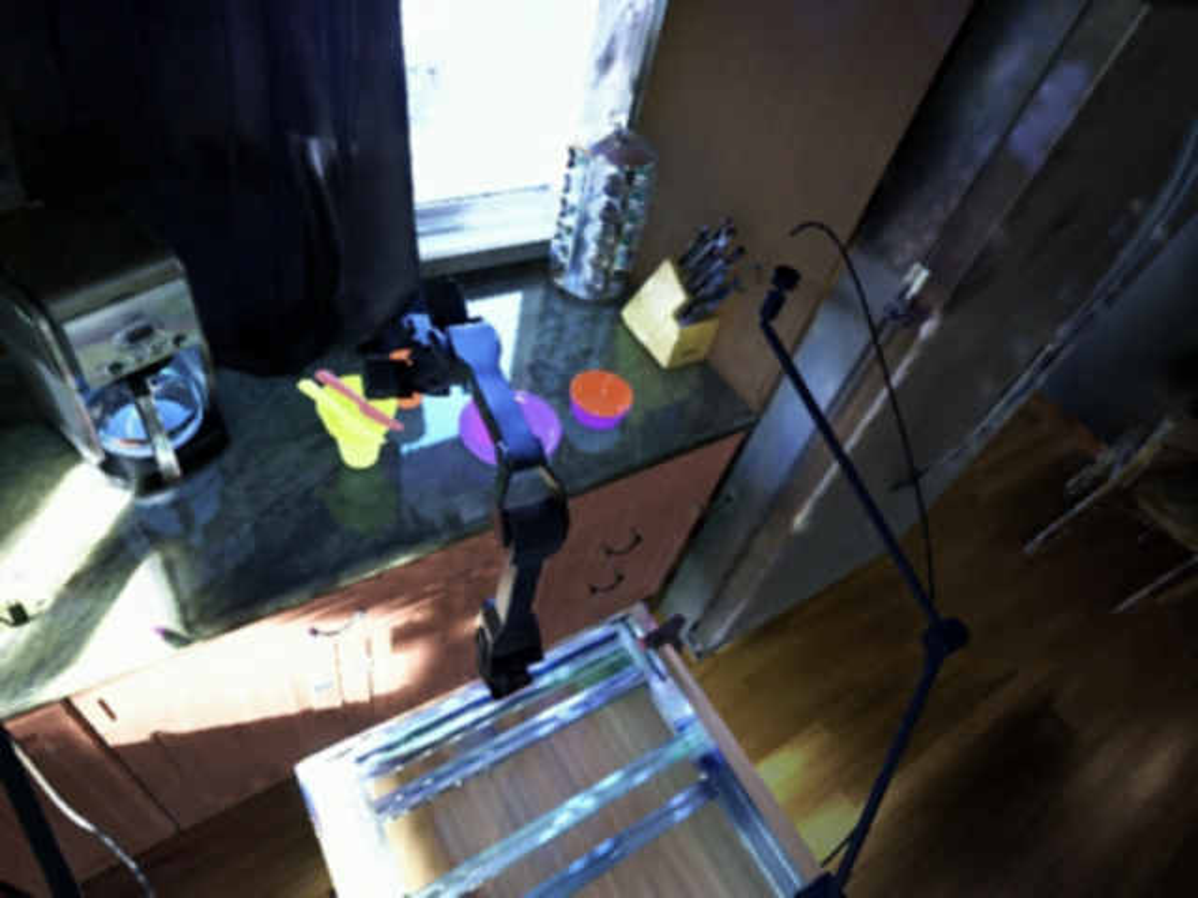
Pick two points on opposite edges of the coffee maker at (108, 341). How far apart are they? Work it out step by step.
Real size ≈ 27.6 cm
Endpoints: (17, 367), (200, 316)
Apparent size = √((200 − 17)² + (367 − 316)²) = 190 px
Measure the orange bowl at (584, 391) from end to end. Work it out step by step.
Real size ≈ 11.7 cm
Endpoints: (571, 393), (632, 393)
Apparent size = 632 − 571 = 61 px
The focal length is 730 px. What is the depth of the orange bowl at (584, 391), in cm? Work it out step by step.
Distance from the camera = focal length × real size / apparent size = 730 × 11.7 / 61 = 140.0 cm
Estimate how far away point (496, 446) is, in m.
0.831
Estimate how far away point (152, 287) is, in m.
0.936
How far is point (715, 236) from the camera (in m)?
1.382
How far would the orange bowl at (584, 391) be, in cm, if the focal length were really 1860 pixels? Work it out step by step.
Distance from the camera = focal length × real size / apparent size = 1860 × 11.7 / 61 = 356.8 cm
